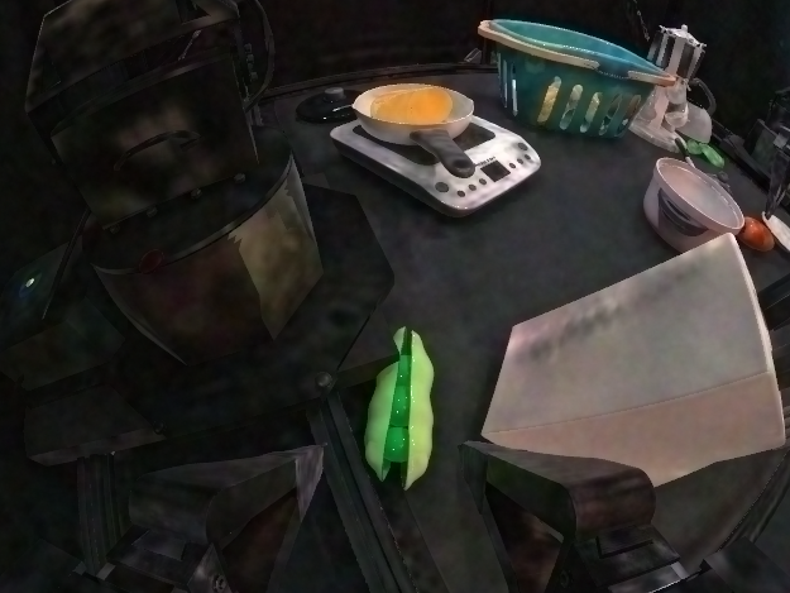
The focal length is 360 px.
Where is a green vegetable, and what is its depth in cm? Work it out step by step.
Pixel: (398, 381)
Edges: (395, 461), (413, 331)
Size in the image = sqrt((413 - 395)**2 + (461 - 331)**2) = 131 px
Physical size ~ 7.1 cm
Distance from the camera = focal length * physical size / size in the image = 360 * 7.1 / 131 = 19.5 cm
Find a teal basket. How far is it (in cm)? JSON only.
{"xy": [619, 68], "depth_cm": 30.1}
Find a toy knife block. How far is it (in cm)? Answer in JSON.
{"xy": [587, 368], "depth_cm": 13.8}
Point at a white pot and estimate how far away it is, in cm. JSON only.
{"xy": [669, 202], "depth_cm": 25.8}
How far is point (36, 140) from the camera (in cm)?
16.9
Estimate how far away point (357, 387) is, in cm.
21.2
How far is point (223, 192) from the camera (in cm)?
14.3
